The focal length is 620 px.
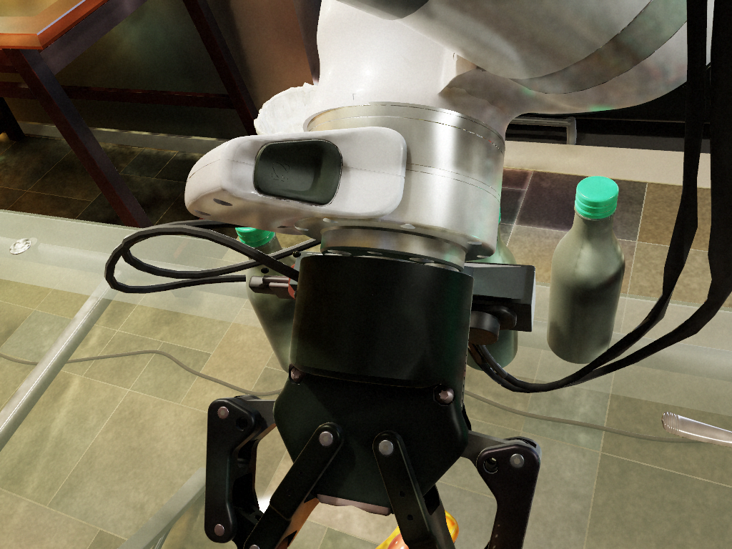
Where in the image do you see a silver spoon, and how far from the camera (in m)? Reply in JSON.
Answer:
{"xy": [675, 426], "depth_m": 0.372}

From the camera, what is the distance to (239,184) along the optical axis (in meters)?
0.208

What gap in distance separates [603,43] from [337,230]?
118mm

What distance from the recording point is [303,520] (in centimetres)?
27.3

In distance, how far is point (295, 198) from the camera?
0.215 metres

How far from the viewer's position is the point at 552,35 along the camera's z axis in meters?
0.178

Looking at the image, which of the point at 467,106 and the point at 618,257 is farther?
the point at 618,257

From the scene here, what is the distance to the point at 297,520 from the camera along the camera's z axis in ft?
0.863

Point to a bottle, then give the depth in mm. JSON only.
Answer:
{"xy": [590, 324], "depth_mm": 453}

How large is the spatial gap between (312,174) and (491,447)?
12.4 cm

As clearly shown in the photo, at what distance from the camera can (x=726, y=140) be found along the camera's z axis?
0.643 feet

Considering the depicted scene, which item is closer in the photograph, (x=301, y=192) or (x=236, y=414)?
(x=301, y=192)

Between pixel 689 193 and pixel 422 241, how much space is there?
0.316ft

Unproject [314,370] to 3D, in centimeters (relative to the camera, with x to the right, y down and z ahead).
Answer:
(-2.0, 3.7, 23.9)

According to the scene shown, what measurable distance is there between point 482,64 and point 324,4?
94 mm

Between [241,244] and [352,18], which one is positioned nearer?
[352,18]

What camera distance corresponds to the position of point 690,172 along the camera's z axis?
0.209 m

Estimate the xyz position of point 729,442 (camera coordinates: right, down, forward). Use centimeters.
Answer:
(21.8, 10.1, 37.0)

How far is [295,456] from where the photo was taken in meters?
0.261
